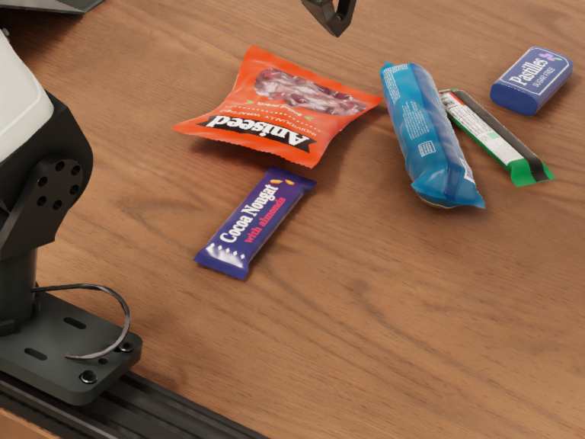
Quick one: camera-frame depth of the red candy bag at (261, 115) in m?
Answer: 1.47
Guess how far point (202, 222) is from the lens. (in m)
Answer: 1.40
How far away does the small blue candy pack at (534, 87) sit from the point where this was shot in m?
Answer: 1.58
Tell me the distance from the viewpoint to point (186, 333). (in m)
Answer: 1.29
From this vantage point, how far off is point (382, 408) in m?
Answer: 1.25
